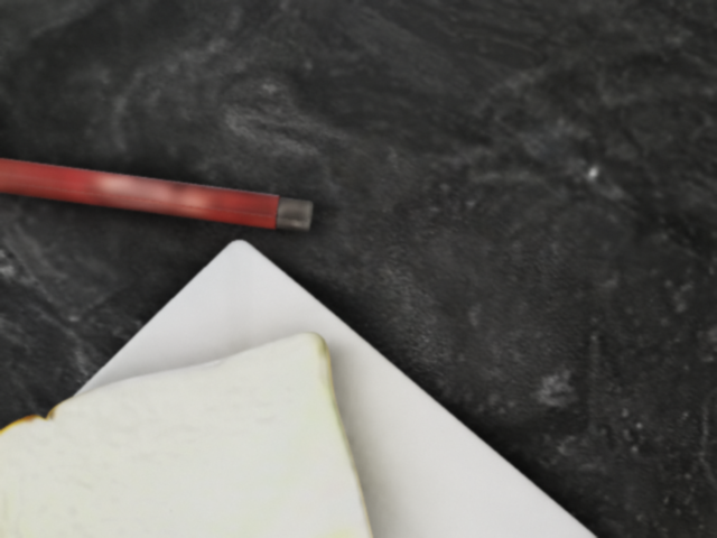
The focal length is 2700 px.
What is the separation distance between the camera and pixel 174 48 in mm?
1039

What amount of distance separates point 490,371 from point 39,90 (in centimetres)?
20.6

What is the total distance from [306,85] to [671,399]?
18.6 cm

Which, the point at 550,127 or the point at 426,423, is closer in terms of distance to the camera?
the point at 426,423

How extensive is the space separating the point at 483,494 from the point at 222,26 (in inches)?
8.68

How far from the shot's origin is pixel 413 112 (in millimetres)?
1028

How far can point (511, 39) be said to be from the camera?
1042mm

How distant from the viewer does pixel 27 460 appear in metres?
0.929

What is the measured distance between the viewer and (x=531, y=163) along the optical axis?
40.15 inches

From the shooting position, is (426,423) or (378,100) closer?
(426,423)

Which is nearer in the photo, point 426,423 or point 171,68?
point 426,423

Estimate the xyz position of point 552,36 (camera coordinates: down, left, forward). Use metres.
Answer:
(-0.090, -0.075, 1.043)

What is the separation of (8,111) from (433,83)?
162mm

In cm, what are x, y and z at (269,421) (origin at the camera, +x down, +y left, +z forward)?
(5.3, 3.1, 93.9)

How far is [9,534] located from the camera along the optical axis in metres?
0.919

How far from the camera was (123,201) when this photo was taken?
39.35 inches

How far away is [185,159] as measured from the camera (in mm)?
1019

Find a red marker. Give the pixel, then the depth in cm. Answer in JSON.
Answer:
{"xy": [59, 181], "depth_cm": 100.0}
